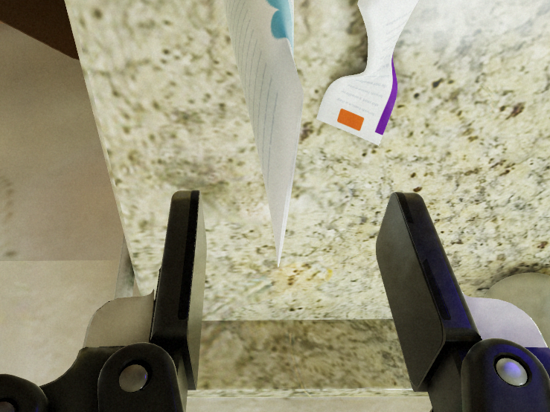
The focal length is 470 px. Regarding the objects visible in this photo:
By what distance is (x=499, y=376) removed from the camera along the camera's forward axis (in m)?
0.075

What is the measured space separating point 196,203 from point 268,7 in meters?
0.078

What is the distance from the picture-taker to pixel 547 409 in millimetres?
71

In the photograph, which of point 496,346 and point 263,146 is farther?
point 263,146

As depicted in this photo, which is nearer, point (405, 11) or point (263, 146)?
point (263, 146)

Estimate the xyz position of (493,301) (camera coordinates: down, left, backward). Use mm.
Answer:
(18, -40, -91)

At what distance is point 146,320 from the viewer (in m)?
0.083

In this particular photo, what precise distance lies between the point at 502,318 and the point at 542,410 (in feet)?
0.064

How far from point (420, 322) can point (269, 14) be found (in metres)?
0.099

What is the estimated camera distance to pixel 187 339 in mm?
79

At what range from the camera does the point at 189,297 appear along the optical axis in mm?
83

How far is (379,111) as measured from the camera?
307mm

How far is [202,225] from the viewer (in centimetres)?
10.8

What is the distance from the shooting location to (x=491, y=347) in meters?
0.078

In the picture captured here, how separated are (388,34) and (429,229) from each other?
202mm

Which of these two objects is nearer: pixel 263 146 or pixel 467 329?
pixel 467 329

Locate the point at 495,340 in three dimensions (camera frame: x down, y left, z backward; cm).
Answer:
(2.1, -3.5, -7.9)
